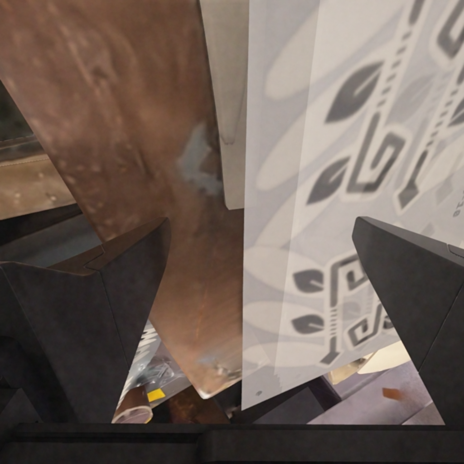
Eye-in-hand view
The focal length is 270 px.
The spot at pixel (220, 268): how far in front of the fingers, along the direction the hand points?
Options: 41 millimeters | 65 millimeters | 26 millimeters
26 millimeters
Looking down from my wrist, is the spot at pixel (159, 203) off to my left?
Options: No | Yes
Yes
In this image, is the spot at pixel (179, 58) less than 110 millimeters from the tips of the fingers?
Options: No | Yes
Yes
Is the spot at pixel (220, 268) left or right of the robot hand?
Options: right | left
left
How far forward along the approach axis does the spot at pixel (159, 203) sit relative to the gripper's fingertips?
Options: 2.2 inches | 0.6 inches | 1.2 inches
0.6 inches
